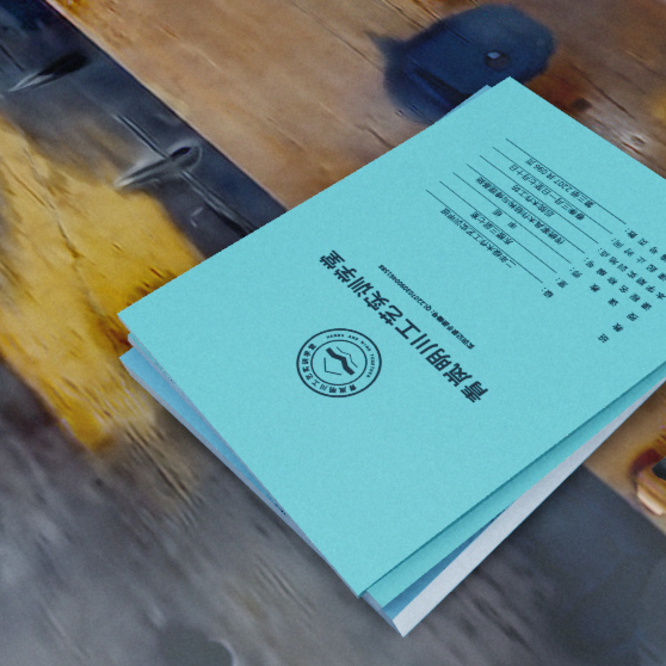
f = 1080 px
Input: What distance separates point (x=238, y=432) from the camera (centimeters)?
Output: About 53.7 cm.
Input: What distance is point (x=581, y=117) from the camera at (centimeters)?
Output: About 69.1 cm.
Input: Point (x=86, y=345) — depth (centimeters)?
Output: About 61.1 cm.
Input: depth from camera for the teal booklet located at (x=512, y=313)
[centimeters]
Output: About 57.2 cm.
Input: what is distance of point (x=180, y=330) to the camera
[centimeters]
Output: About 57.8 cm.
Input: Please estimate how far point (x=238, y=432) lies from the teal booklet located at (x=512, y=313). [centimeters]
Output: About 15.8 cm.
